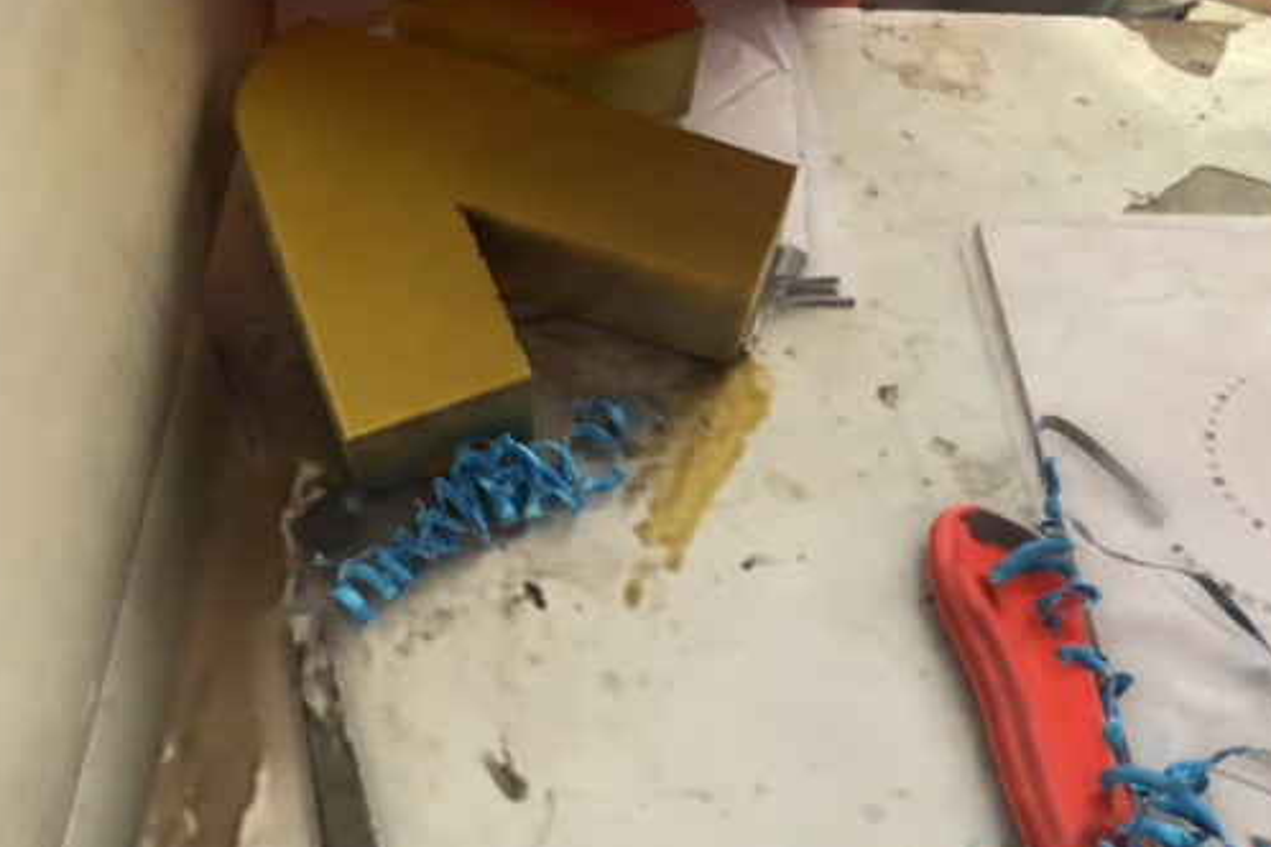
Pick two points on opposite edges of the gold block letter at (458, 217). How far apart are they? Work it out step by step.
Actual size: about 19.6 cm
Edge pixels: (283, 280), (697, 132)
Size in pixels = sqrt((697 - 283)^2 + (280 - 132)^2) = 440 px
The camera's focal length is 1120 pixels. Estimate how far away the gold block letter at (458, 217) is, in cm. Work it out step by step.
Distance = focal length * actual size / size in pixels = 1120 * 19.6 / 440 = 49.9 cm
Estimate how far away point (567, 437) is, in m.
0.465
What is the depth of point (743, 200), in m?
0.486
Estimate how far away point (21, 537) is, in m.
0.345
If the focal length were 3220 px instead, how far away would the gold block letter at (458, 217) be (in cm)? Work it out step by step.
Distance = focal length * actual size / size in pixels = 3220 * 19.6 / 440 = 143.4 cm
